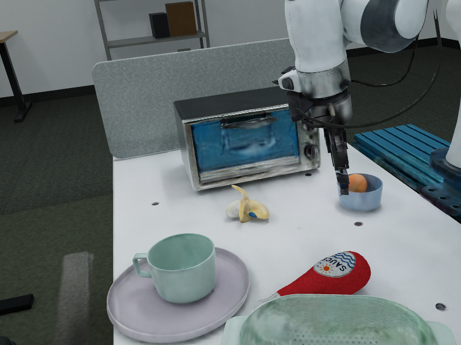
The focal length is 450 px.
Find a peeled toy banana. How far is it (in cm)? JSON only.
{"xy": [252, 210], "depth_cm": 108.2}
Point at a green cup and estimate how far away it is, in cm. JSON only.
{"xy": [190, 254], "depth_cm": 91.5}
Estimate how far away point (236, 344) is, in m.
0.612
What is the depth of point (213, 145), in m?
1.196
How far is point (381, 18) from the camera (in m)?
0.668
